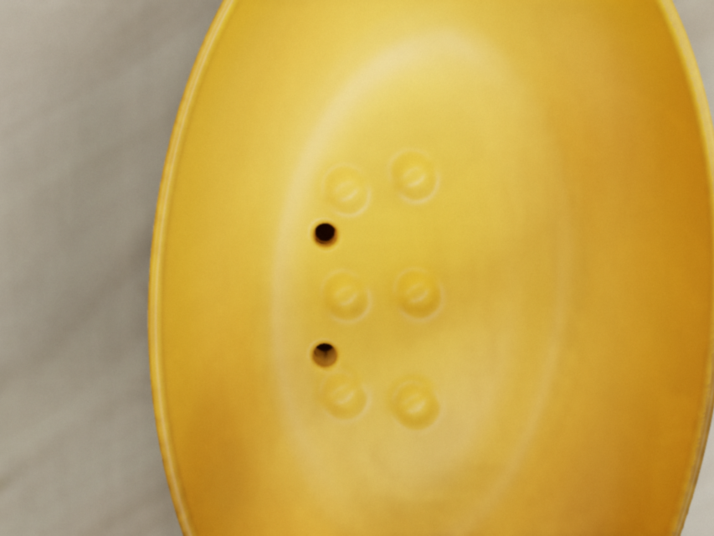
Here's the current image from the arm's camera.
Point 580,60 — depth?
Roughly 0.134 meters.
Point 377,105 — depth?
Roughly 0.144 meters.
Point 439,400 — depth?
Roughly 0.149 meters.
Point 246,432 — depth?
Roughly 0.140 meters.
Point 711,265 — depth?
Roughly 0.117 meters.
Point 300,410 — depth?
Roughly 0.148 meters.
